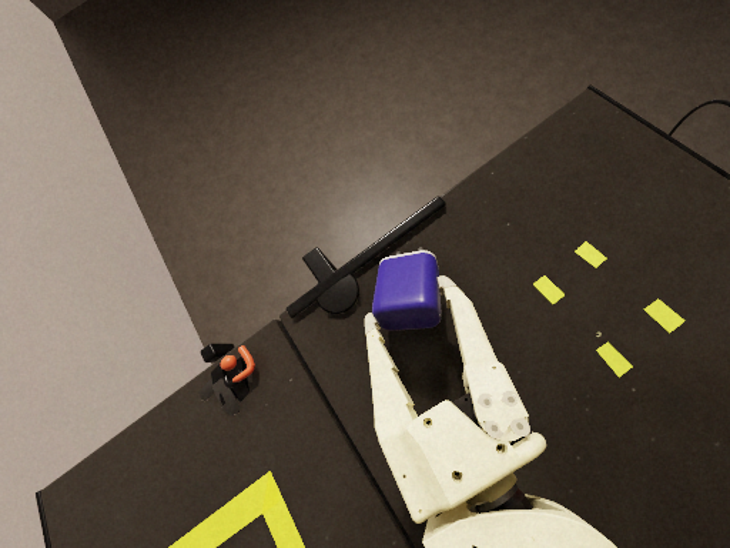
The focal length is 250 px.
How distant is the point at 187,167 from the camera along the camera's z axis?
1.267m

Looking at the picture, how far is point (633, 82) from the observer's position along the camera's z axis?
3.416 feet

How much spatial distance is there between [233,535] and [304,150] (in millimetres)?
1278

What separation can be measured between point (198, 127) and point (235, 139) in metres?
0.247

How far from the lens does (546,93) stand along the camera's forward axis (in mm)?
1085

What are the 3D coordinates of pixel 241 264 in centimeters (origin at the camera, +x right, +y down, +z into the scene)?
(-52.2, -3.9, 107.9)

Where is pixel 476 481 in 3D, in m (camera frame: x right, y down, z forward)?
(0.044, 0.081, 0.100)

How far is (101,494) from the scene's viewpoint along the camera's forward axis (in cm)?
20.8

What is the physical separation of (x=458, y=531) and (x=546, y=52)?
1.699 meters

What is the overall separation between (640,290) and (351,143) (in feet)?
3.864

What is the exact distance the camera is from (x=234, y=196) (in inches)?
46.41

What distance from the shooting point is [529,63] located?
113.8 centimetres

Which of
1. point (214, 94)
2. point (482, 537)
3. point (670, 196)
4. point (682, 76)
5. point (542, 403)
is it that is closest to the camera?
point (482, 537)

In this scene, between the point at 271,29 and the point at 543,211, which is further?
the point at 271,29

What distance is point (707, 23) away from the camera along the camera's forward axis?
106.3 centimetres

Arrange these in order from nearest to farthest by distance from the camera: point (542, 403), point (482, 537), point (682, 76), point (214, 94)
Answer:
point (482, 537)
point (542, 403)
point (682, 76)
point (214, 94)

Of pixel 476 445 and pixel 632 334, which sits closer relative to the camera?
pixel 476 445

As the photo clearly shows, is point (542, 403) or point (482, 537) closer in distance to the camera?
point (482, 537)

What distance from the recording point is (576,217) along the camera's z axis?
0.211 meters

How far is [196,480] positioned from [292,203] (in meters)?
1.053

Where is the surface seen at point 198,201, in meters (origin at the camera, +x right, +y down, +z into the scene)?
(-0.783, -0.339, 1.200)

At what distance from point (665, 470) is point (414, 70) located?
152.9 cm

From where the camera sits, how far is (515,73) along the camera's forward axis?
113.5cm
